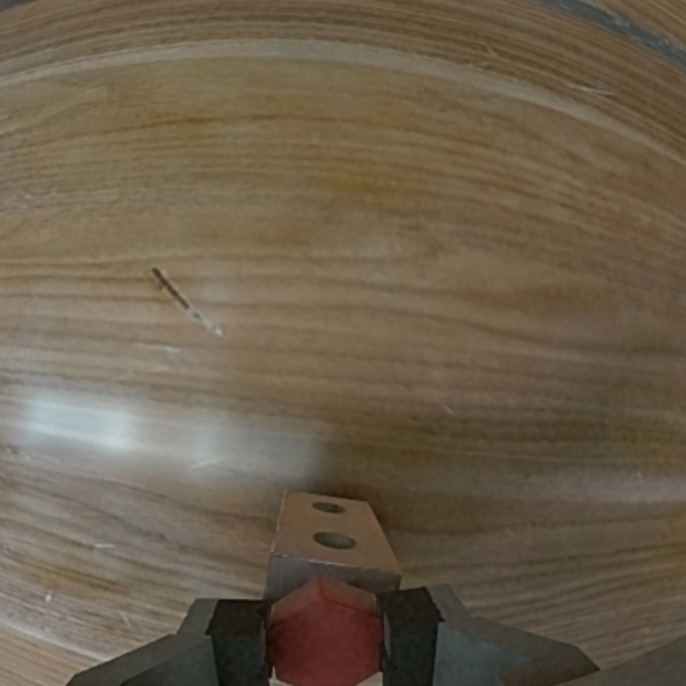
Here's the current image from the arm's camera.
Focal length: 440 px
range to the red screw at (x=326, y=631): 2.8 in
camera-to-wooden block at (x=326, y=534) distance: 4.2 in
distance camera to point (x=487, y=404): 6.4 in
